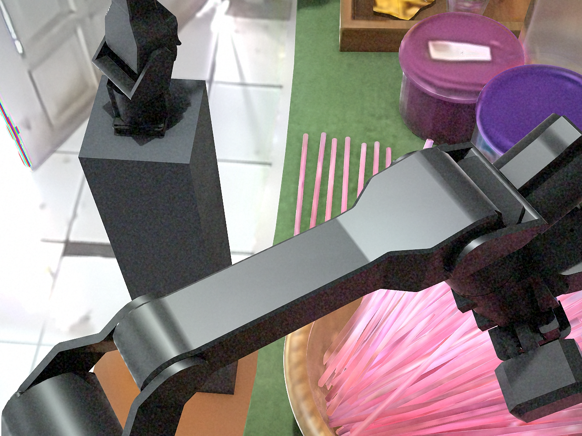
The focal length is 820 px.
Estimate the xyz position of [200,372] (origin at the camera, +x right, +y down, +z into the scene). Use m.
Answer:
(-0.047, 0.080, 0.423)

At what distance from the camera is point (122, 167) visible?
3.377 ft

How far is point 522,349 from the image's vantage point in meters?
0.612

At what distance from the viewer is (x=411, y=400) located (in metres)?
0.748

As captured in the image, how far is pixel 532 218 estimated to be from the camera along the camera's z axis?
502 millimetres

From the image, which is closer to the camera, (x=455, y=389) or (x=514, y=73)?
(x=455, y=389)

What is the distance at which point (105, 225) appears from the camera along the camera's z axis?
3.769ft

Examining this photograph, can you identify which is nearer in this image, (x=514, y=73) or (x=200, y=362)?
(x=200, y=362)

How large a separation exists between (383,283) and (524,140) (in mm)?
146

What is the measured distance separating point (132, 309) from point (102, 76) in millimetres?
729

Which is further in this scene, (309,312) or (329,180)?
(329,180)

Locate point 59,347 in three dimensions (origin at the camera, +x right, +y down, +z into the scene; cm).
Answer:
(-12.8, 7.2, 45.2)

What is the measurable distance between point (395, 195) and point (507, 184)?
0.088 m

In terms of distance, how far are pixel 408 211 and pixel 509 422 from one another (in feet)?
0.939

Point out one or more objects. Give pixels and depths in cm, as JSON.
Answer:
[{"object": "pink straws", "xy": [429, 403], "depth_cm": 73.1}]

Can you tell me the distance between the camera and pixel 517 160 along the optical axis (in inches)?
20.38

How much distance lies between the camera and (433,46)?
38.46 inches

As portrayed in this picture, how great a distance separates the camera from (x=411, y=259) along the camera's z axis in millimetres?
458
